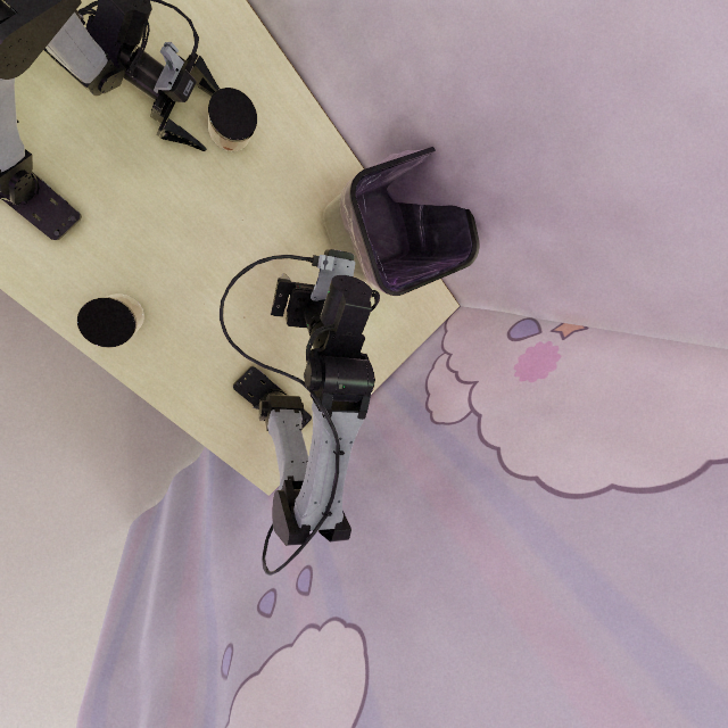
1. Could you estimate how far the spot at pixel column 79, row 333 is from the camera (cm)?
80.4
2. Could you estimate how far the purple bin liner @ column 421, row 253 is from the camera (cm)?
90.9
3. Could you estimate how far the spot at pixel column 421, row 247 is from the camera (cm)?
91.1
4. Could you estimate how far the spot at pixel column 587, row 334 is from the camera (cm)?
72.6
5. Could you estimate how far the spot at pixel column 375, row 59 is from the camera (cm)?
61.9
